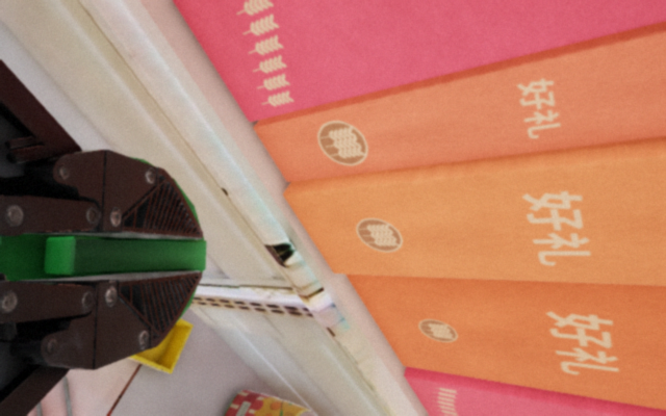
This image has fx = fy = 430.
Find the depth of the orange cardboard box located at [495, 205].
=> 342 mm.
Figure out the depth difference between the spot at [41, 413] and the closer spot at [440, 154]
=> 74 mm.
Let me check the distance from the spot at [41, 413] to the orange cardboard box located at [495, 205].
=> 471 mm.
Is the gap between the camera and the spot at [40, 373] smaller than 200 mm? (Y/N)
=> Y.
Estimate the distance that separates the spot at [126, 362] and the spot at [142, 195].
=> 436 mm.
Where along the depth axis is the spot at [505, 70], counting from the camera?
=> 282 mm.
